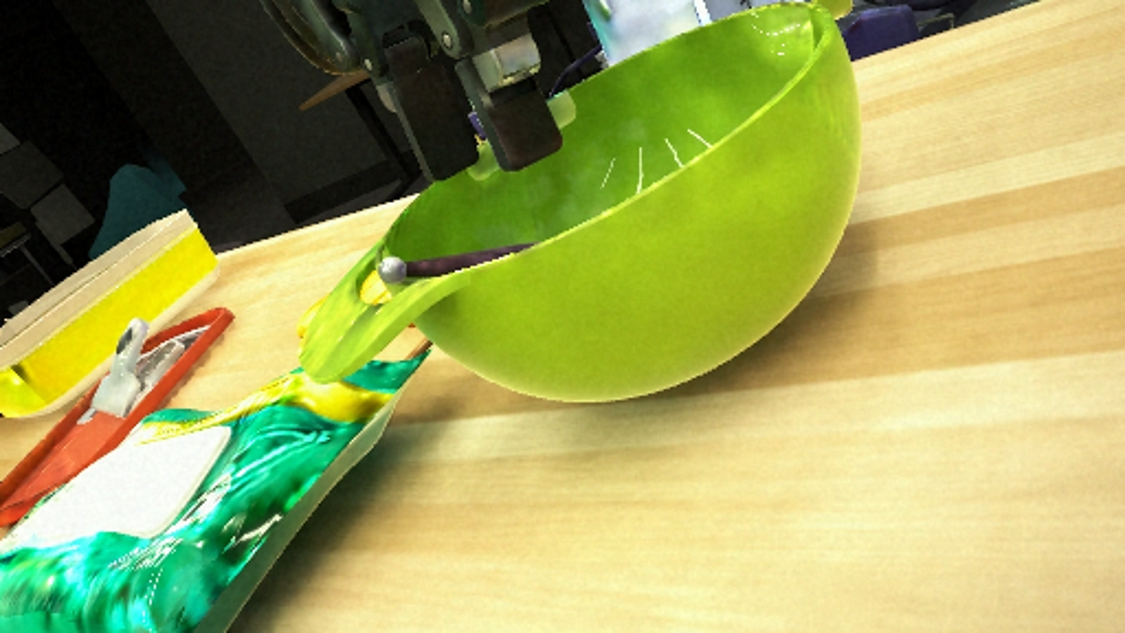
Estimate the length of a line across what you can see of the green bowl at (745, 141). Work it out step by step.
Actual size: about 19.0 cm
Edge pixels: (327, 384), (861, 117)
Size in the image = sqrt((861 - 327)^2 + (384 - 117)^2) = 597 px
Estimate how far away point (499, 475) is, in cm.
36.2
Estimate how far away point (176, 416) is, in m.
0.492
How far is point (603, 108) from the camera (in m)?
0.438
